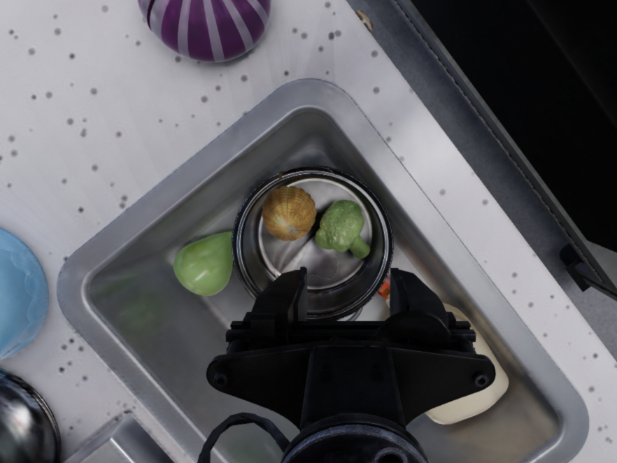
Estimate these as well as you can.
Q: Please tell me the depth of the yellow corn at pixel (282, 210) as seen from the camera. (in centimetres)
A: 22.9 cm
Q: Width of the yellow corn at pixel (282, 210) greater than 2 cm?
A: yes
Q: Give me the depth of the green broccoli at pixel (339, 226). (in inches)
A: 9.3 in
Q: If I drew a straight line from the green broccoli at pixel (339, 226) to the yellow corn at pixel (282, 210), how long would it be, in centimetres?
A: 3.6 cm
